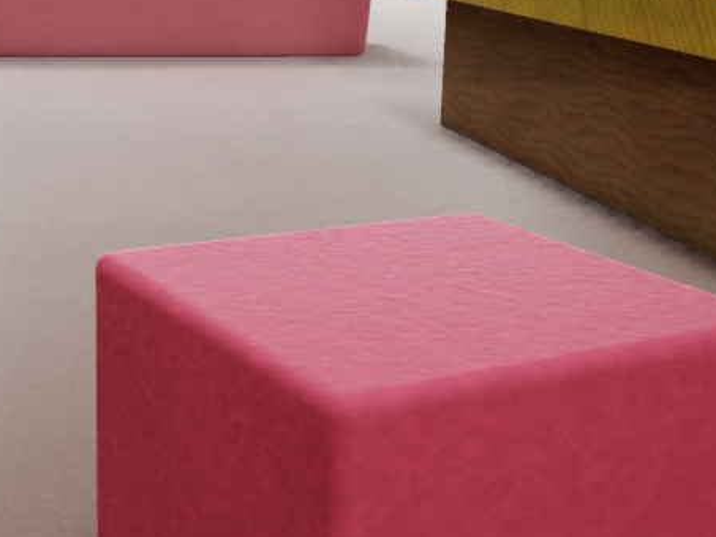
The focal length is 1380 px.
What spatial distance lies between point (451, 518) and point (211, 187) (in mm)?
394

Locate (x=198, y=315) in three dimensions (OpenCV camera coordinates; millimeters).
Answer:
(-18, 5, 153)

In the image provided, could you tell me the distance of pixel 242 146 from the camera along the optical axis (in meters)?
0.610

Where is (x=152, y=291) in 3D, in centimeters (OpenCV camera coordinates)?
(-2.4, 0.3, 16.3)

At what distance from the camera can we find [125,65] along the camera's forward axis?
2.881ft

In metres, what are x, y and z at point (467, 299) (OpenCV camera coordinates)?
(0.013, 0.004, 0.162)

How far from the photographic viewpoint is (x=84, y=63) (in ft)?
2.883

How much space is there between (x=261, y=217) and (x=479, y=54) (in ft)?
0.633

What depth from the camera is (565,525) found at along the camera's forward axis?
14.7 cm

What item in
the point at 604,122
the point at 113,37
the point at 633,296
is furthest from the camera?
the point at 113,37

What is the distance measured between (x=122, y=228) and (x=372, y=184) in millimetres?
121

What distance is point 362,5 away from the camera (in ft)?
3.130

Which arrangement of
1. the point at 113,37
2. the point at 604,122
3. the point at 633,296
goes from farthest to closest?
1. the point at 113,37
2. the point at 604,122
3. the point at 633,296

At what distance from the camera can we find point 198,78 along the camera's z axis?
0.830m

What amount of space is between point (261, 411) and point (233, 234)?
12.31 inches

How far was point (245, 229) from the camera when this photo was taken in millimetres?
458

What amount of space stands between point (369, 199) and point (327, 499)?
0.382 m

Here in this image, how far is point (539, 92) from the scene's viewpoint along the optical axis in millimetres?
565

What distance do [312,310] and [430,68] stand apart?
77.7 centimetres

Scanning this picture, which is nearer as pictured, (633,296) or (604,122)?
(633,296)

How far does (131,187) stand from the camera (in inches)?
20.35
